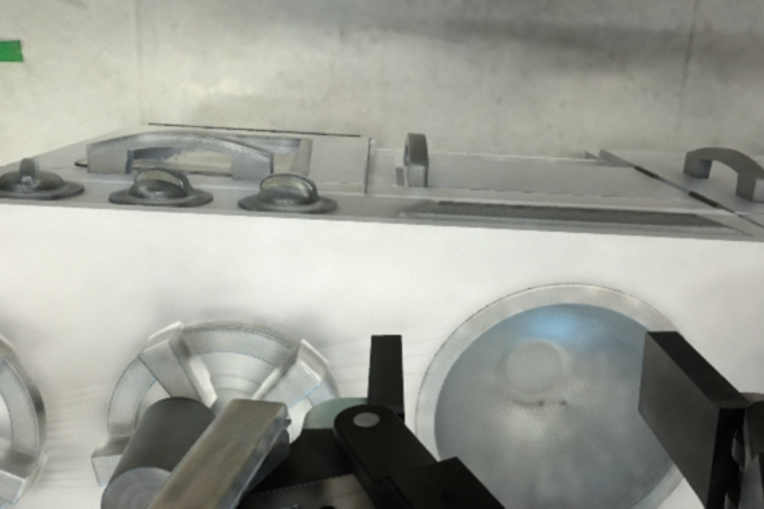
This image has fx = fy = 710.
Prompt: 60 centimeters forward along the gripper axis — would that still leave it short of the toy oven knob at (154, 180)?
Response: no

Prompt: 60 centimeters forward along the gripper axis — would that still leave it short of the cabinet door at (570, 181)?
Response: no

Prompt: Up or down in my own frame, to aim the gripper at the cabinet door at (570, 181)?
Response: down

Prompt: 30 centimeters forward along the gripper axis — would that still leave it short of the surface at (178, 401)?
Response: no

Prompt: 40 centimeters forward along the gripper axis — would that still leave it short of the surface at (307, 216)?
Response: no

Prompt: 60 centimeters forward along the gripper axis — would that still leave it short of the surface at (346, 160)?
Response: no

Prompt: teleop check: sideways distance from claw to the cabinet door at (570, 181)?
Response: right 4.4 inches

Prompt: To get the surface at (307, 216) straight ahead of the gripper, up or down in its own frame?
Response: down

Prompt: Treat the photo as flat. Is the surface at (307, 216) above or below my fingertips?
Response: above

